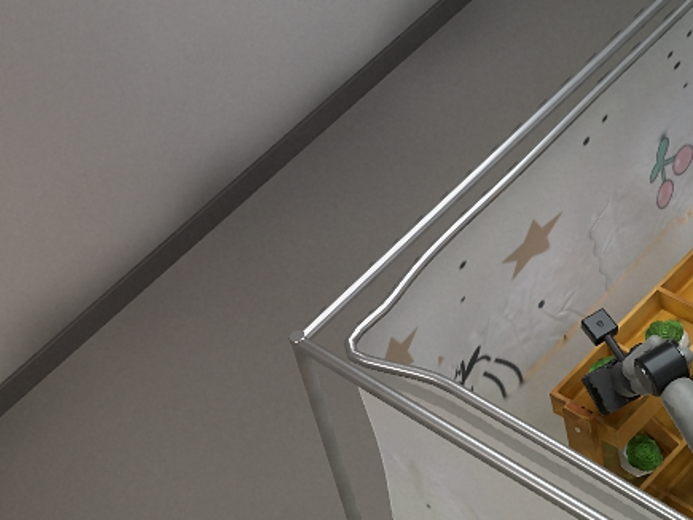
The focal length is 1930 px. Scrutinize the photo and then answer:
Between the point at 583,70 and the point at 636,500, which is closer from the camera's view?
the point at 636,500

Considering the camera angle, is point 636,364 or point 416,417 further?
point 636,364

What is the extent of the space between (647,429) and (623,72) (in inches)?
23.91

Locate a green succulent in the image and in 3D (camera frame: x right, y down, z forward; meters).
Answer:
(631, 455), at (0.455, 0.312, 3.096)

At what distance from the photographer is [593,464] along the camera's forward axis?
95.51 inches

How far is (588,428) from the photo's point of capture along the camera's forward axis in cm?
295.6

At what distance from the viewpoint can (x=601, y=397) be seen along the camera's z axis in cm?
291.9

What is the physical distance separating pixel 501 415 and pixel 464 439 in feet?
0.196

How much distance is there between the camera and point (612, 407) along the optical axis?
2.896m

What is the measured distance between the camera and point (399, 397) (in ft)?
8.384

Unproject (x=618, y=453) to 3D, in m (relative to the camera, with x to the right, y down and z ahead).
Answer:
(0.438, 0.311, 3.117)

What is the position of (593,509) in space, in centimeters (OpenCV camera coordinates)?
(30.3, 30.6, 237.8)

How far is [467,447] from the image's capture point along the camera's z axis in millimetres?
2484

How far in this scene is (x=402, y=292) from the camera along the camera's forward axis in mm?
2696

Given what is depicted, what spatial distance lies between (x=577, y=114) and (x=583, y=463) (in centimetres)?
64.8

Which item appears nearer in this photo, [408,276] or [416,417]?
[416,417]

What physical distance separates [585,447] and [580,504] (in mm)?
627

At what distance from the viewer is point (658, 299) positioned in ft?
10.270
